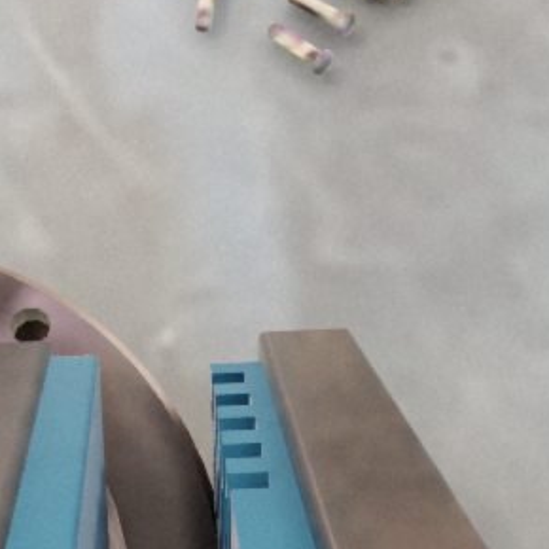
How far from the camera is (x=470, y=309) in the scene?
0.156m

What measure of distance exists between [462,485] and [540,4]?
65 millimetres

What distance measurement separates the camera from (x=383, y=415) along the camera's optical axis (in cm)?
6.8

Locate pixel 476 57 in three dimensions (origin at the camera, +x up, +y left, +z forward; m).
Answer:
(0.027, -0.025, 0.170)

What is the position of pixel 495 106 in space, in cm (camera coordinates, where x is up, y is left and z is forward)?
(2.1, -2.7, 16.7)

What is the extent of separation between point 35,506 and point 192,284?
9.7 centimetres

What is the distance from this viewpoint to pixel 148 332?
15.2cm

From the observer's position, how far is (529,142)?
16.5 centimetres

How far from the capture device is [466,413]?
151 millimetres

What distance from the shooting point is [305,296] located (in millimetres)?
155

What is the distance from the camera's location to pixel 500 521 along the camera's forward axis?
146 millimetres

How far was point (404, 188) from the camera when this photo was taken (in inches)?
6.37

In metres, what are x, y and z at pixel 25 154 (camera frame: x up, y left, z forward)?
(0.015, 0.031, 0.161)

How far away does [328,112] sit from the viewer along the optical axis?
0.543 feet
